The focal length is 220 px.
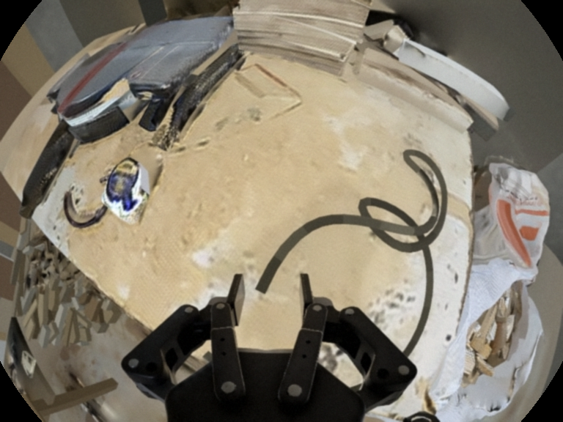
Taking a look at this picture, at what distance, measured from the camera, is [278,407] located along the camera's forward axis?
2.38 inches

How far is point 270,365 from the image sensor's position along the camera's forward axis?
0.082 metres

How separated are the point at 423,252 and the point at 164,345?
0.239m

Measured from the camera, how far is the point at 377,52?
0.286m

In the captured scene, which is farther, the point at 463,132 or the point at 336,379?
the point at 463,132

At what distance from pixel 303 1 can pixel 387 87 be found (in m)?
0.185

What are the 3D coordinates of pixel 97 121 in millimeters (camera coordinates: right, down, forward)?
(-276, -135, 229)

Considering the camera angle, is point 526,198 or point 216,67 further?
point 526,198

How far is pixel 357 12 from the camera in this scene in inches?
7.70

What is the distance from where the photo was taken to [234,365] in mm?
75

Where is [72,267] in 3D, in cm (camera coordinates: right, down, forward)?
(-99.9, 26.9, 69.1)

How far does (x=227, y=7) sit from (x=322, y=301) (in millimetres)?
442

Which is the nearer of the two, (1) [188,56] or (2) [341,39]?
(1) [188,56]

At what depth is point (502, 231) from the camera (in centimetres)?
39.2

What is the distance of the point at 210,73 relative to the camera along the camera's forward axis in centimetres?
25.7

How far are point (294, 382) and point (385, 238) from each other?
0.164m

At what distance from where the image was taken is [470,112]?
0.860ft
